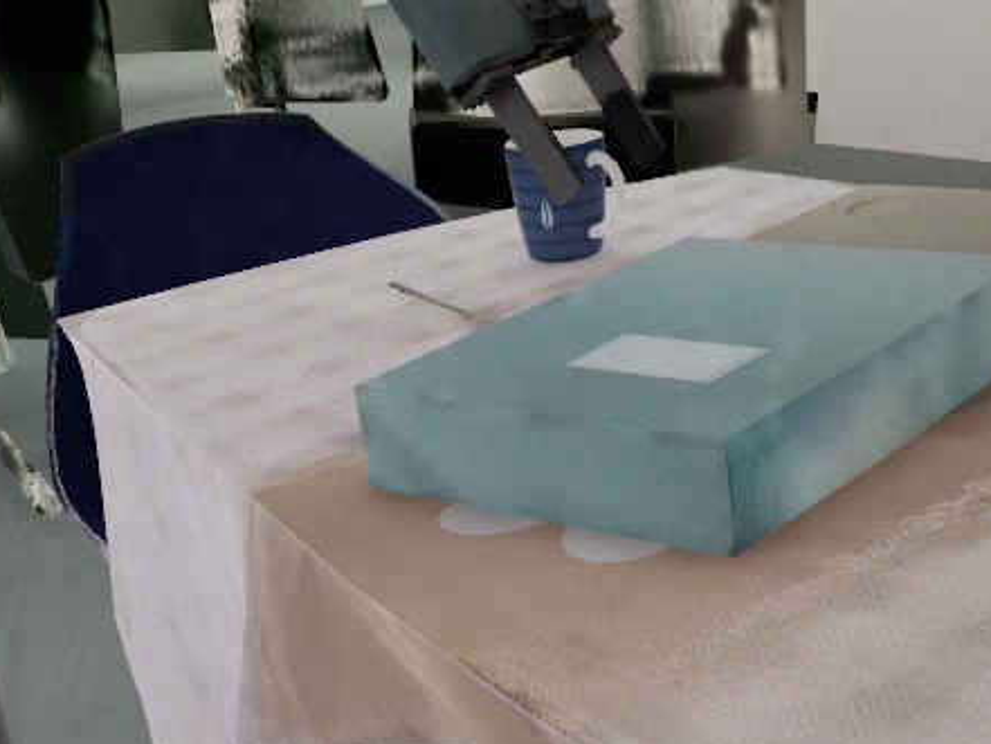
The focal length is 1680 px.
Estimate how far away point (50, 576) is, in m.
2.897
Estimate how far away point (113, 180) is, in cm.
166.3
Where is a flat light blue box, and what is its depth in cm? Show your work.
Pixel: (776, 367)
Edges: (375, 376), (950, 411)
Size in the image = √((950 − 375)² + (411 − 376)²) = 576 px
True size ≈ 30.7 cm
Depth = focal length × true size / size in the image = 1680 × 30.7 / 576 = 89.5 cm
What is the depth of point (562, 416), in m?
0.801
